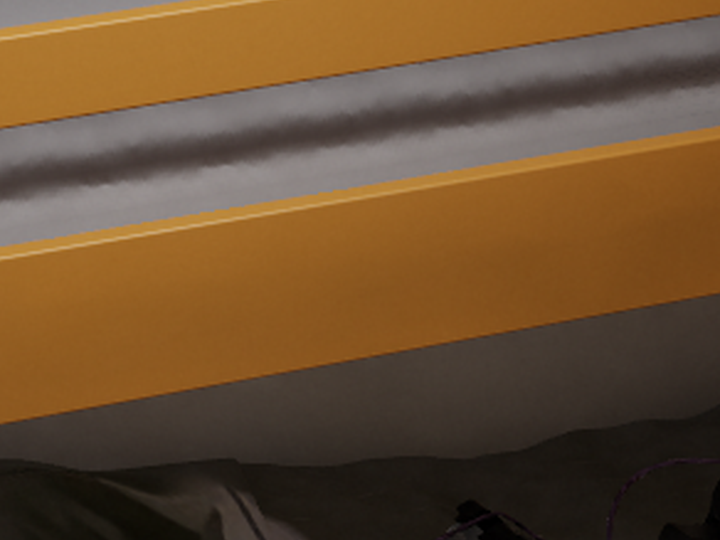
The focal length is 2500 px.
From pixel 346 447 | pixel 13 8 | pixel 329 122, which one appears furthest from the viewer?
pixel 346 447

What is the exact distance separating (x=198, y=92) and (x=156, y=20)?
0.065 metres

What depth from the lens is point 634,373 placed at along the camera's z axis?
3584 millimetres

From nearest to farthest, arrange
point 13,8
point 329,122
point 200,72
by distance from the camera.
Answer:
1. point 200,72
2. point 329,122
3. point 13,8

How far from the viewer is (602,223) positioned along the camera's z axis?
1.972m

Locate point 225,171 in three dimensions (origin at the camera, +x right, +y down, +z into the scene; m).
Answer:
(-0.104, -0.076, 1.938)

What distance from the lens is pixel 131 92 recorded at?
6.020ft

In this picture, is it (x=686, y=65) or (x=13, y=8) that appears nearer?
(x=686, y=65)

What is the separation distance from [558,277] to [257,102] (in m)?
0.281

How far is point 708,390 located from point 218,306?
5.962 ft

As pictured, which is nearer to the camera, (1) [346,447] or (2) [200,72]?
(2) [200,72]

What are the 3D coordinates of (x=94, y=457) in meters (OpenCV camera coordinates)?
(-0.363, 0.257, 3.434)

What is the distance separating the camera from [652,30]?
2100 mm

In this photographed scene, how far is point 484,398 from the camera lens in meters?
3.541

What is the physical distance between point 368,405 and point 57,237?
1645 mm

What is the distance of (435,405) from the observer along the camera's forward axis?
11.573ft

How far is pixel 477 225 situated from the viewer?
6.388 feet

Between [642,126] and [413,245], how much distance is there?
217mm

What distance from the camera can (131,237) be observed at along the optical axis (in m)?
1.883

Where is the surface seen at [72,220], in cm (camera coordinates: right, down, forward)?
(-22.0, -3.8, 192.0)

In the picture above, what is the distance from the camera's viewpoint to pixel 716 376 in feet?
11.872

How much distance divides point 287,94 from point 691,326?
1.647 m

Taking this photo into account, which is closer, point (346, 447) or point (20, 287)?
point (20, 287)
